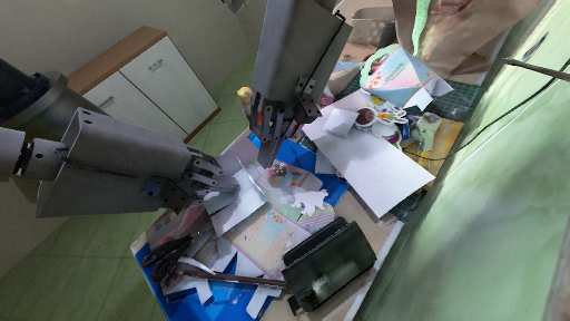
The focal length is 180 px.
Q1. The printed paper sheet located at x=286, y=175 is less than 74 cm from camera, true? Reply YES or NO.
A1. YES

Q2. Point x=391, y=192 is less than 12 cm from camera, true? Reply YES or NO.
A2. NO

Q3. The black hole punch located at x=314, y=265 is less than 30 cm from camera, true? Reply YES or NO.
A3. YES

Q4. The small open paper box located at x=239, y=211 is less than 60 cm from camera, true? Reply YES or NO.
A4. YES

